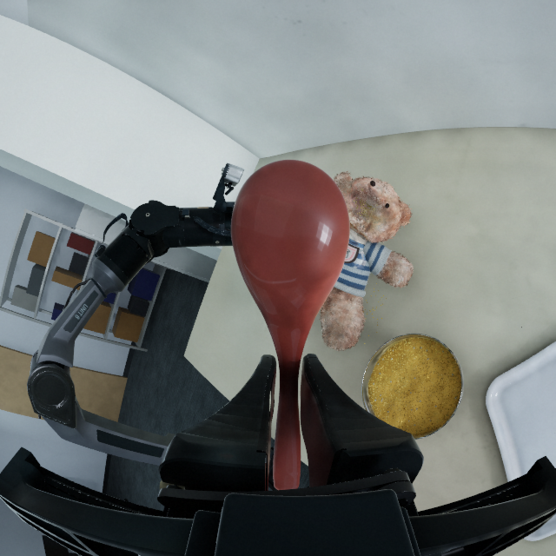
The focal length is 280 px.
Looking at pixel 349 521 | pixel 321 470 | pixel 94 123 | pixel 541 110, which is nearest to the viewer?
pixel 349 521

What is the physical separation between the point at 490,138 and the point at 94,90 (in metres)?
0.93

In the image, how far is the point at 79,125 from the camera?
52.9 centimetres

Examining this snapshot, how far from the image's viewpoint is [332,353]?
49.2 centimetres

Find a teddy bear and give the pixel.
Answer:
(373, 221)

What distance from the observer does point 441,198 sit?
0.42 metres

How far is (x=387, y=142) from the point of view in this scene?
54.4 centimetres

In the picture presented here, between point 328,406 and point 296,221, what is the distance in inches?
2.22

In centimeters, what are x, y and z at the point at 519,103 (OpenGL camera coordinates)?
(40.4, 29.1, -28.3)

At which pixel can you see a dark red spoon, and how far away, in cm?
(287,265), 8.9 cm

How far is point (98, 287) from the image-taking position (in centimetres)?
30.7

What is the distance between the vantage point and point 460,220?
0.39m

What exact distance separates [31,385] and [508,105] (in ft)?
2.60

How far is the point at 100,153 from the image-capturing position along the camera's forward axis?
587 millimetres

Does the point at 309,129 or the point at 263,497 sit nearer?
the point at 263,497

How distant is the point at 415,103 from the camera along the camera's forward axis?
42.1 centimetres

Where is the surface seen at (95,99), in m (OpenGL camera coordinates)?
(-0.483, 0.474, -0.536)

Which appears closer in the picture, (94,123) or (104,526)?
(104,526)

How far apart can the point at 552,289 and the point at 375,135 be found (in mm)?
488
